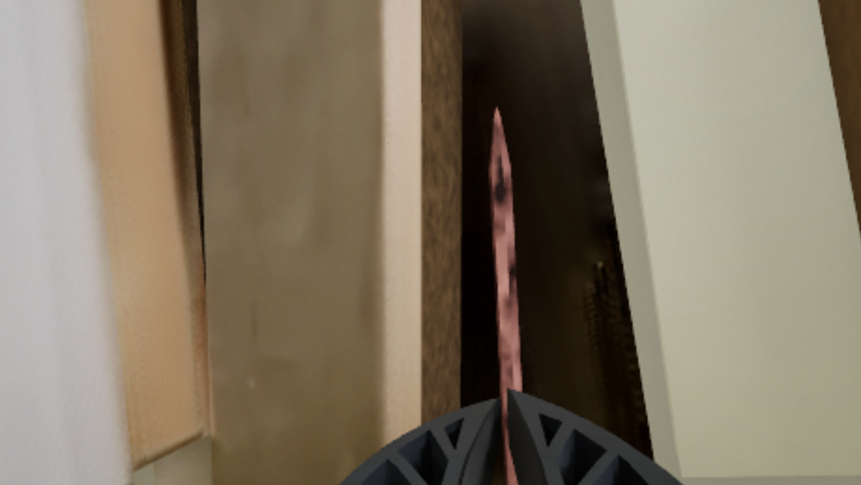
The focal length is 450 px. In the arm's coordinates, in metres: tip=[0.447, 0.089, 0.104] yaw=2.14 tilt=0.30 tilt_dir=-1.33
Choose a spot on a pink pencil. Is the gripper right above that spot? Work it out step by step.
Pink pencil: pixel (498, 244)
Spot straight below the gripper: (528, 374)
Offset right in the picture ≈ -0.008 m
Offset up in the picture ≈ 0.043 m
Picture right, in the arm's axes = (cos(yaw), sin(yaw)) = (cos(2.14), sin(2.14)) = (-0.539, 0.842)
Picture up, in the arm's axes = (-sin(yaw), cos(yaw)) = (-0.842, -0.539)
Move = offset right * picture right + offset up * picture up = -0.008 * (-0.539, 0.842) + 0.043 * (-0.842, -0.539) = (-0.032, -0.030) m
New position = tip + move = (0.447, 0.089) + (-0.032, -0.030) = (0.415, 0.059) m
Length of the move = sqrt((-0.032)^2 + (-0.030)^2) = 0.044 m
Lined up (within 0.02 m)? 0.044 >= 0.02, so no
